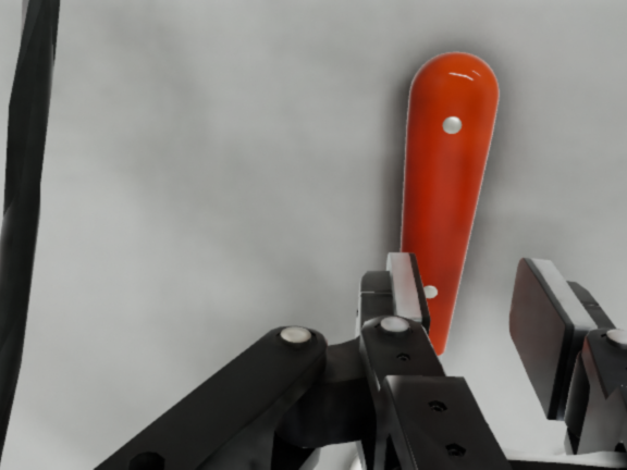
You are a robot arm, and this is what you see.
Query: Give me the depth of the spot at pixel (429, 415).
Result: About 9.2 cm.
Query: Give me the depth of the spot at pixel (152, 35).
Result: About 16.7 cm.
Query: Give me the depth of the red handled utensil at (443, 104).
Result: About 16.1 cm.
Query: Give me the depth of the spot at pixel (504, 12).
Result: About 16.0 cm.
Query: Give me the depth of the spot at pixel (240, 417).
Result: About 9.9 cm.
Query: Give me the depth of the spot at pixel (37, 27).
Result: About 8.7 cm.
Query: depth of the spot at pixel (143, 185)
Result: It's roughly 19.0 cm from the lens.
